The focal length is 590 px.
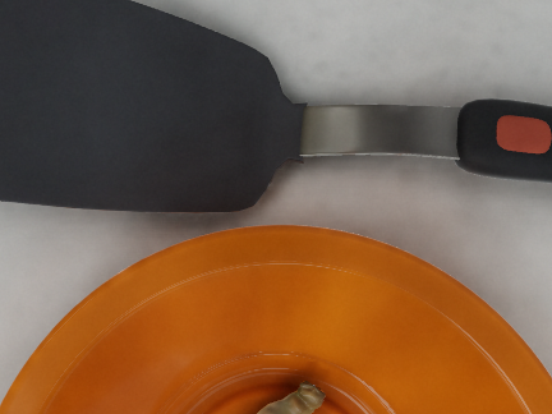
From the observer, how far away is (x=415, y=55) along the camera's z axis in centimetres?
22.3

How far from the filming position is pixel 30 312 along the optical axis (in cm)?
20.1

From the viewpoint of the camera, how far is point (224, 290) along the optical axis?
0.570 ft

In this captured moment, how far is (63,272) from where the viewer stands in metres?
0.204

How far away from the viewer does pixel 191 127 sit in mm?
201

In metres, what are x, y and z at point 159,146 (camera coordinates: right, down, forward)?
(-0.040, -0.020, 0.196)

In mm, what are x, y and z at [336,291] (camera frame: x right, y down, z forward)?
(17, 25, 177)

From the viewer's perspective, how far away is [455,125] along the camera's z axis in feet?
0.641

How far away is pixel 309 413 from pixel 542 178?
0.347ft

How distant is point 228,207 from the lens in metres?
0.205

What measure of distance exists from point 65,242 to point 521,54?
7.13 inches

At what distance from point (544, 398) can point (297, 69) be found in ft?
0.435

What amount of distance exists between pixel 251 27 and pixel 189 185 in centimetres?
6.7

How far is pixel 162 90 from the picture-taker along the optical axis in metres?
0.198
